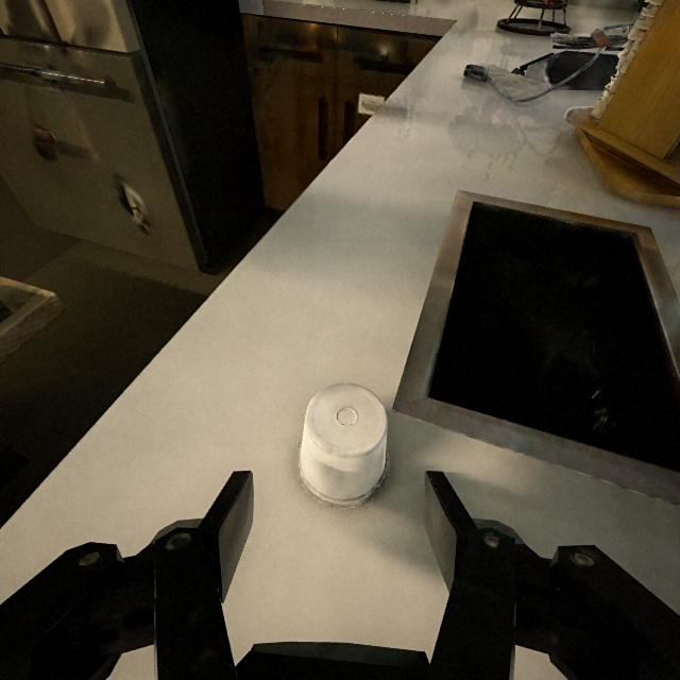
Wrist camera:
Question: How far away from the viewer does the black wire rack at (x=537, y=3) sit in centimeters?
Answer: 98.2 centimetres, roughly.

Question: Which one is farther, camera-wise: the spot at (x=214, y=87) or the coffee pod at (x=343, y=435)?
Answer: That's the spot at (x=214, y=87).

Question: Is the spot at (x=156, y=172) or is the spot at (x=523, y=223) the farther one from the camera?
Answer: It would be the spot at (x=156, y=172).

Question: Which of the spot at (x=83, y=139) or the spot at (x=257, y=660) is the shorter distance from the camera?
Answer: The spot at (x=257, y=660) is the nearer one.

Question: Looking at this photo, is the spot at (x=312, y=130) farther from the camera than the spot at (x=497, y=380)? True or false?
Answer: true

